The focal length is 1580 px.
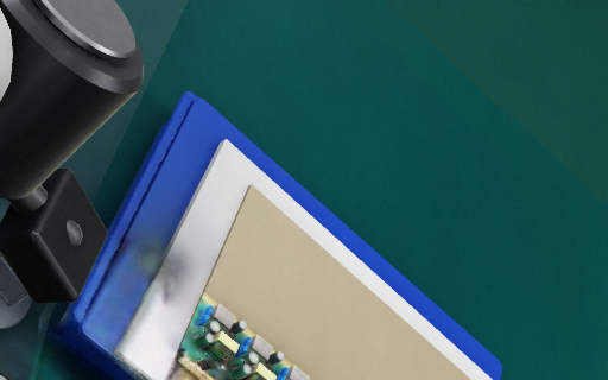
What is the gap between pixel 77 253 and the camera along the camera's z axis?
25.68 inches

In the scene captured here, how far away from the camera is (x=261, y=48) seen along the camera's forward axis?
111.6 centimetres

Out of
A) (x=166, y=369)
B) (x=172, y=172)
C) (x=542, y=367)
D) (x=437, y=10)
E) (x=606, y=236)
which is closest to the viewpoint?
(x=166, y=369)

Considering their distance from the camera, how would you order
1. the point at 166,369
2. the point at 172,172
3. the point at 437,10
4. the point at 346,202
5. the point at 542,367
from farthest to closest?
1. the point at 437,10
2. the point at 542,367
3. the point at 346,202
4. the point at 172,172
5. the point at 166,369

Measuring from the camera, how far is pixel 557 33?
2.73 metres

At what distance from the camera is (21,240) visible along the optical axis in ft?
2.06

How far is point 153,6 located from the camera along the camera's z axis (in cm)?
105.6

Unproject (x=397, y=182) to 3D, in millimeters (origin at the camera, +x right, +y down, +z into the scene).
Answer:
(68, -6, 1159)

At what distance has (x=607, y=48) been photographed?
282.4cm

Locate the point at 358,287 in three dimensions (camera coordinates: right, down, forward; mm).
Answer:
(35, 63, 1011)

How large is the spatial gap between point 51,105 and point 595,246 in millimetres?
900

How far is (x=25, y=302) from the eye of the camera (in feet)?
2.90

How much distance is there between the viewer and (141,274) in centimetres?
90.8

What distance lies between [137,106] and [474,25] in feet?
5.31

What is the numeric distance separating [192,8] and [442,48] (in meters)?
1.43

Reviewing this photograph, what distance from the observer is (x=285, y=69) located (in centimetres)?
112.4

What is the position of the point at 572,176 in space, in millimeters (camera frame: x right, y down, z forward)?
(225, -11, 1317)

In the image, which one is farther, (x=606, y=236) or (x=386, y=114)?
(x=606, y=236)

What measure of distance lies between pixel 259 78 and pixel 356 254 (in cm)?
15.1

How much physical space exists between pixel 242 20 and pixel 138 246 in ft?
0.84

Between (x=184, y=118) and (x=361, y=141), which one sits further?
(x=361, y=141)

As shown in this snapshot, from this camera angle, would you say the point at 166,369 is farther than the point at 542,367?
No

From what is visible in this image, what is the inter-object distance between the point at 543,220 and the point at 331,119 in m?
0.23
